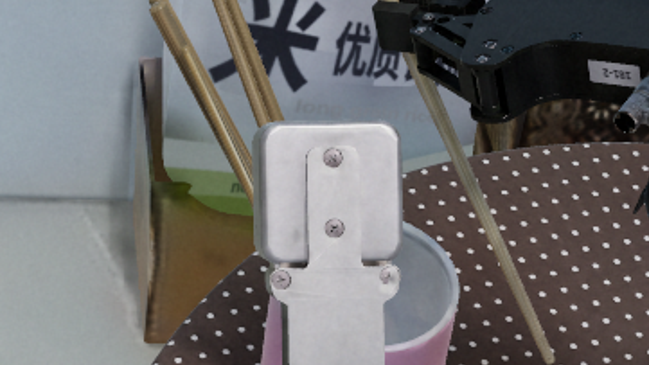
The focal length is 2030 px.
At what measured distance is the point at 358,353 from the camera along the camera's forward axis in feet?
1.920

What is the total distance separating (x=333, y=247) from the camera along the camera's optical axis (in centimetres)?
58.4

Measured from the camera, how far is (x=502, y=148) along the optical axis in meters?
1.881

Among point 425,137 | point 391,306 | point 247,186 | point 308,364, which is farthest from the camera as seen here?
point 425,137

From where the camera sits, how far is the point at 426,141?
1.780 meters

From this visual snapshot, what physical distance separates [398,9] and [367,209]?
208mm

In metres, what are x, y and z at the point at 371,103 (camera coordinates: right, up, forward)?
(0.040, 0.068, 1.746)

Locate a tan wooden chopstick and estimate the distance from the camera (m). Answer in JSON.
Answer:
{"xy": [259, 106], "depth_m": 0.876}

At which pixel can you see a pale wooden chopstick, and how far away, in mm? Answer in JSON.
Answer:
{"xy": [500, 249], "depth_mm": 834}

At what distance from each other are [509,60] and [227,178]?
1.091m

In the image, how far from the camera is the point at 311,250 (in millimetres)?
583

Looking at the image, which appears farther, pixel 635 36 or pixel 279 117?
pixel 279 117

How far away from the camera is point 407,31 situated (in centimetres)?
78.3

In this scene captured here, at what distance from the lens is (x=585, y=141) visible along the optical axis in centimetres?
182.5

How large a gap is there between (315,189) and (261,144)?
20 millimetres

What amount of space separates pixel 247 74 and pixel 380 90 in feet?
2.865

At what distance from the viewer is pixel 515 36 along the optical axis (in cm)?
73.9

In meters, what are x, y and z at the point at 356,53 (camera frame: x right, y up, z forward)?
(0.027, 0.109, 1.712)

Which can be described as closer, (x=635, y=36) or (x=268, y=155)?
(x=268, y=155)
